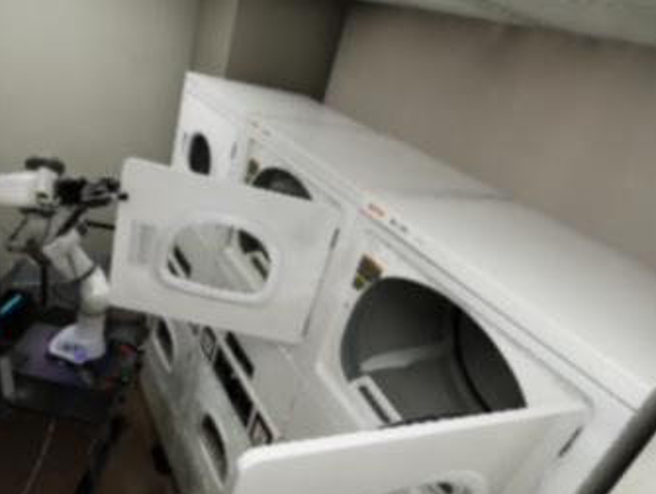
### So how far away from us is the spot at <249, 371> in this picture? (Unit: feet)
It's about 5.5 ft away.

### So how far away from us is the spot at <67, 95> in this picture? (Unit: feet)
It's about 7.4 ft away.

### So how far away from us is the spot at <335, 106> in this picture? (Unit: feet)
It's about 8.3 ft away.

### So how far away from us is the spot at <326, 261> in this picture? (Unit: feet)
It's about 4.2 ft away.

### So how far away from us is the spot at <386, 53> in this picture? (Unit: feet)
It's about 7.3 ft away.

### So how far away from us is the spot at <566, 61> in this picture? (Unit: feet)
It's about 5.2 ft away.

